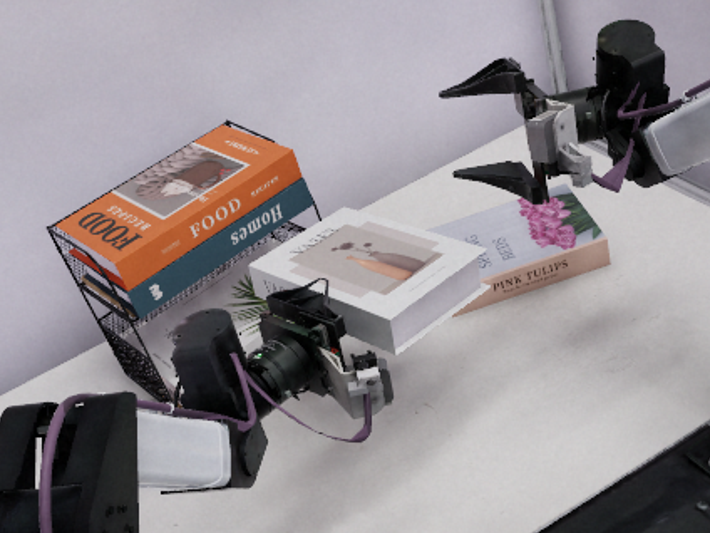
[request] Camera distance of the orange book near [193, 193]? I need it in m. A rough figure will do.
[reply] 1.2
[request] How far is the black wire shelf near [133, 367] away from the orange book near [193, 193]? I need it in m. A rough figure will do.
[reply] 0.3
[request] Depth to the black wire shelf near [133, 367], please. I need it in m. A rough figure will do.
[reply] 1.4
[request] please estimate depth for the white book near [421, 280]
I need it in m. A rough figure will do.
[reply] 1.0
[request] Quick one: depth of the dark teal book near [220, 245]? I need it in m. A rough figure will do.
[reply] 1.2
